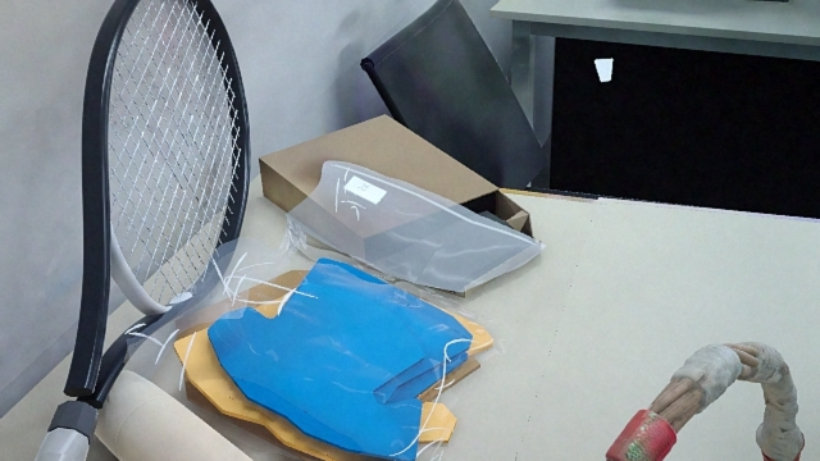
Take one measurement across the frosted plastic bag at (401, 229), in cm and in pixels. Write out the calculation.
True size ≈ 20.5 cm
Edges: (314, 189), (501, 275)
Apparent size = √((501 − 314)² + (275 − 189)²) = 206 px
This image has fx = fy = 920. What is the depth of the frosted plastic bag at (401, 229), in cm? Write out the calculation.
Depth = focal length × true size / apparent size = 920 × 20.5 / 206 = 91.6 cm
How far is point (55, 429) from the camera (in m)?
0.609
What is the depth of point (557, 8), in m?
1.759
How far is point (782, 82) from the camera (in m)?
2.074
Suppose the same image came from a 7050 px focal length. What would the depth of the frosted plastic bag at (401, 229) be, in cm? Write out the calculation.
Depth = focal length × true size / apparent size = 7050 × 20.5 / 206 = 701.6 cm
